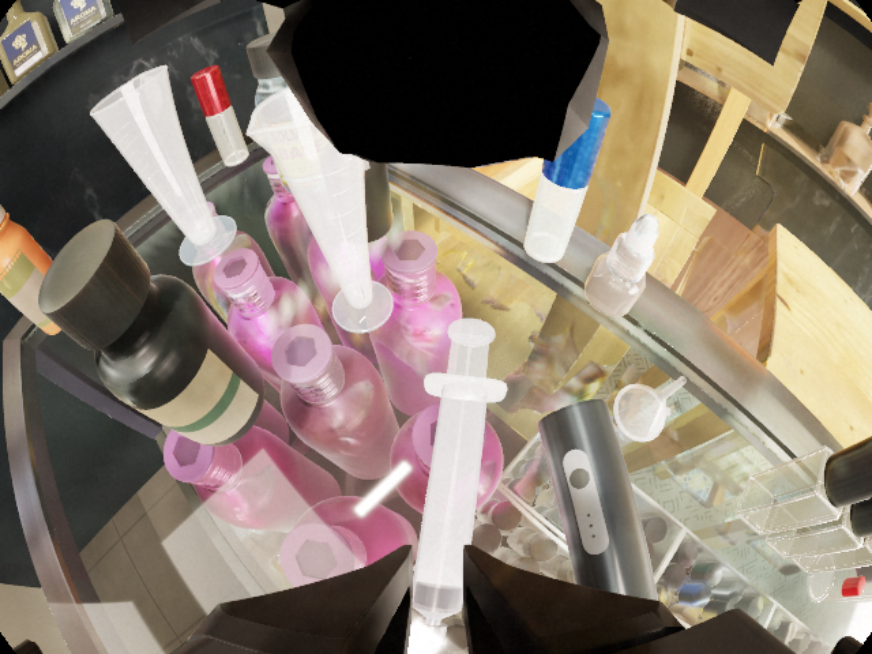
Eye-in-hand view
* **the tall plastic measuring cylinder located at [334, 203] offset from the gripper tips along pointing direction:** 1.1 cm.
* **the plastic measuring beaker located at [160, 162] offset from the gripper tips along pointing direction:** 4.0 cm.
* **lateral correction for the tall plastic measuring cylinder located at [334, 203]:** Left.
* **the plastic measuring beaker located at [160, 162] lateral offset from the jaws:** 15.1 cm left.
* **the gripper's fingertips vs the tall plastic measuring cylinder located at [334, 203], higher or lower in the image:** Lower.
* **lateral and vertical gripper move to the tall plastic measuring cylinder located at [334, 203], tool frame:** 3.4 cm left; 11.4 cm up.
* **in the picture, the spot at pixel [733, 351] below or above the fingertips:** Above.
